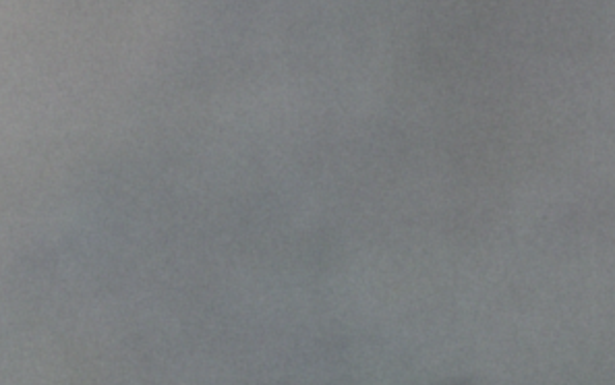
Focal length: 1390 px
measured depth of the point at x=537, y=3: 6.6 inches
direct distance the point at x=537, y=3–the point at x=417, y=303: 1.6 inches
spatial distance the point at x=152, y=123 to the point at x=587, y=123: 2.1 inches
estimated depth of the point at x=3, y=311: 7.1 inches
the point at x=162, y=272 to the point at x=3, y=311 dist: 0.9 inches
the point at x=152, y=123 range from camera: 6.8 inches
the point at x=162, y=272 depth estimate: 7.1 inches
